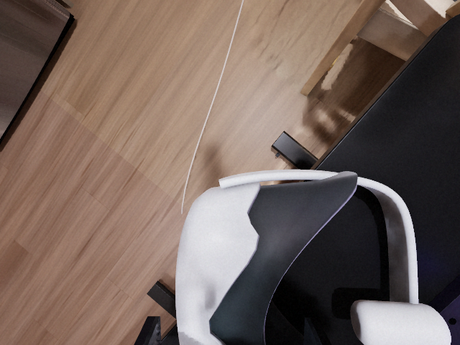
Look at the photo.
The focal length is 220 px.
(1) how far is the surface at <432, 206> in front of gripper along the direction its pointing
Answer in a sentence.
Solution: Moving straight along its axis, the tool tip reaches the level of the surface at <432, 206> after 5.7 centimetres.
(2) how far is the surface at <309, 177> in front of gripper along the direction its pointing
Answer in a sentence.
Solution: Moving straight along its axis, the tool tip reaches the level of the surface at <309, 177> after 2.2 centimetres.
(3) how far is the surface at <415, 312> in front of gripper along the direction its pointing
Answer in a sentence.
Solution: Moving straight along its axis, the tool tip reaches the level of the surface at <415, 312> after 1.3 centimetres.
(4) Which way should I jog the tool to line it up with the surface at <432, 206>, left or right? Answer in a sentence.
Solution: To center on the surface at <432, 206>, the arm must translate right.
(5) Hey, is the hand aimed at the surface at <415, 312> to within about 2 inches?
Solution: nope
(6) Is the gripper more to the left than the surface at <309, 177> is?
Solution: yep
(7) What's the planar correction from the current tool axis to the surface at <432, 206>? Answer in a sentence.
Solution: The sideways and vertical offset from the gripper's axis to the surface at <432, 206> is 18.0 centimetres to the right and 5.8 centimetres up.
